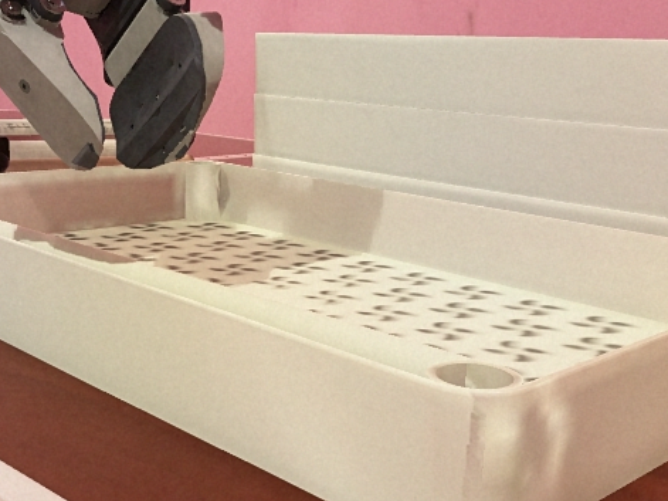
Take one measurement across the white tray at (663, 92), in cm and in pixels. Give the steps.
Real size ≈ 3.3 cm
Edge pixels: (547, 118), (549, 38)
Apparent size = √((549 - 547)² + (118 - 38)²) = 80 px
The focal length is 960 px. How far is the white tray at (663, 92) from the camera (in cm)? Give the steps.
Depth = focal length · real size / apparent size = 960 · 3.3 / 80 = 39.6 cm
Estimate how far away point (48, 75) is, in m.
0.291
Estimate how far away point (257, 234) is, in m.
0.460
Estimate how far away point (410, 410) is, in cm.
17.9
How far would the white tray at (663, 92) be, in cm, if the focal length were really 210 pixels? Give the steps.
Depth = focal length · real size / apparent size = 210 · 3.3 / 80 = 8.7 cm
